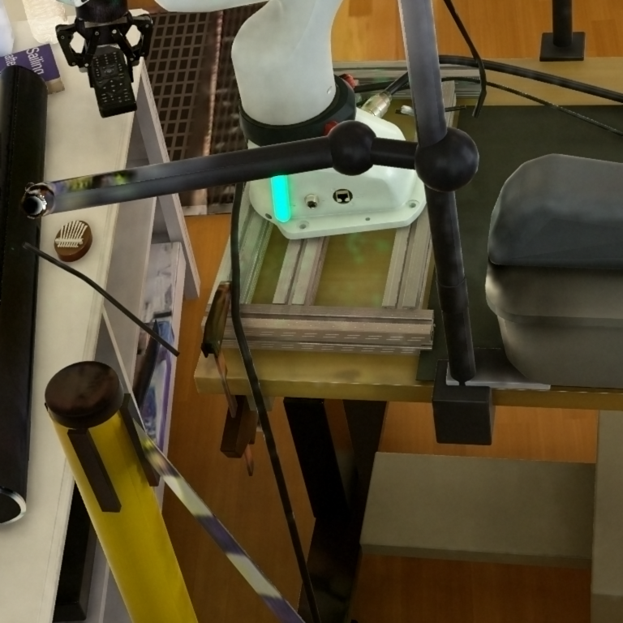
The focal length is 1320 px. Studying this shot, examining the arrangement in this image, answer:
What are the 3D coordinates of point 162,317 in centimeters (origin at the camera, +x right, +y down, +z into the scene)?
(-27.0, 1.1, 239.4)

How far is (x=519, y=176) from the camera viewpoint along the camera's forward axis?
1.308 m

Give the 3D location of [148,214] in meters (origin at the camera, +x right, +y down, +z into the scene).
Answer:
(-0.286, -0.170, 2.316)

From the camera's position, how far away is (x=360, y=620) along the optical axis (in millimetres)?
2094

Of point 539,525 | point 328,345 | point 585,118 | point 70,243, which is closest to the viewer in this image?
point 328,345

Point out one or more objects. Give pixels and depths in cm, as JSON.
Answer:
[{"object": "dark grey rounded block", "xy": [556, 215], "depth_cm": 127.3}]

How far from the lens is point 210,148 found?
2982mm

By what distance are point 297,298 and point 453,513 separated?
690 mm

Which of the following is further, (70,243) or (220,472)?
(220,472)

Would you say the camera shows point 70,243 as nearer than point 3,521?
No

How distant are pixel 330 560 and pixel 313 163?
0.972 m

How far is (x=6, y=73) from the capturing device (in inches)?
78.88

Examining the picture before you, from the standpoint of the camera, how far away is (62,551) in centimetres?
149.7

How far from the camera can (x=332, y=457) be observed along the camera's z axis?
1.971m

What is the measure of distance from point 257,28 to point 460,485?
92.2 centimetres

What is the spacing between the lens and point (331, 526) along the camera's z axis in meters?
2.082

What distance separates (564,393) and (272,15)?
519 mm

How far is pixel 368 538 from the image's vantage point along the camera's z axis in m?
2.055
